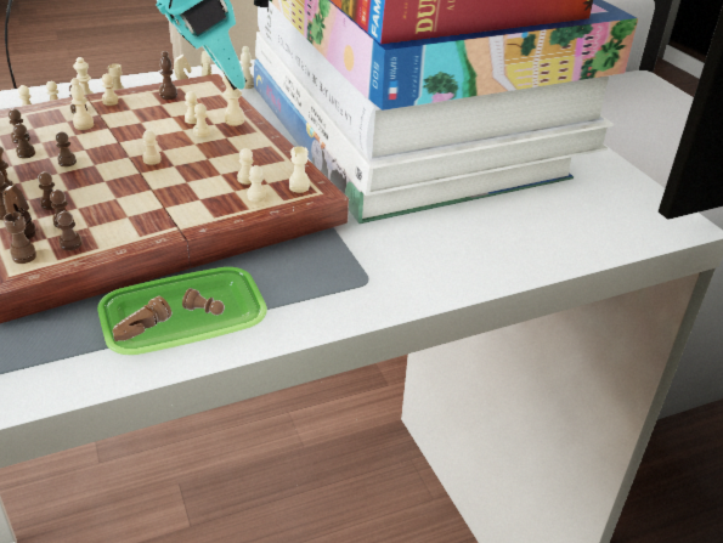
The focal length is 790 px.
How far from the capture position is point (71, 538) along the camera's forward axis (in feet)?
4.149

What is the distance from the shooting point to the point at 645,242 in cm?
67.9

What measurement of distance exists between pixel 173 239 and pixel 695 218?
1.507 ft

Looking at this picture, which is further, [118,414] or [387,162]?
[387,162]

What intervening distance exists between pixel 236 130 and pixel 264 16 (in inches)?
6.00

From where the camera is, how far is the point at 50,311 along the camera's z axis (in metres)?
0.574

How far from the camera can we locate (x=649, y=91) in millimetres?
1668

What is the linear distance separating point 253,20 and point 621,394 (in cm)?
157.8

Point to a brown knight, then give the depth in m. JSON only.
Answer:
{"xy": [141, 321], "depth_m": 0.547}

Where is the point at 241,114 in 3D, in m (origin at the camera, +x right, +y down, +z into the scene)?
(-0.113, -0.147, 0.744)

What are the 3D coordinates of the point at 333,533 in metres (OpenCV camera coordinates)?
(-0.045, 0.426, 1.290)

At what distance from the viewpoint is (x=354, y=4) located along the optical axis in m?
0.623

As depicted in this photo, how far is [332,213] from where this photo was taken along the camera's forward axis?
66.4cm

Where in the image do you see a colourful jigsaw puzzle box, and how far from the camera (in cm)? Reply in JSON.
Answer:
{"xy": [574, 61], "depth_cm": 66.4}

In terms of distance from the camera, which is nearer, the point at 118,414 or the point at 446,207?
the point at 118,414

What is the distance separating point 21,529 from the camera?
4.184 feet

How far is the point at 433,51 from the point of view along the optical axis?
60.2cm

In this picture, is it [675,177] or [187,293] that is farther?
[675,177]

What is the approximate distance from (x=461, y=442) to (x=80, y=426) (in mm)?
843

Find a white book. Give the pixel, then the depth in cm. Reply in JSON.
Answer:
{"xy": [438, 163], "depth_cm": 67.1}

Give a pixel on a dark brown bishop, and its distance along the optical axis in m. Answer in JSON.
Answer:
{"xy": [171, 91], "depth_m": 0.794}

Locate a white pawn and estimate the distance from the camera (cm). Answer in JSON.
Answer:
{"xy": [256, 171], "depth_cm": 63.9}
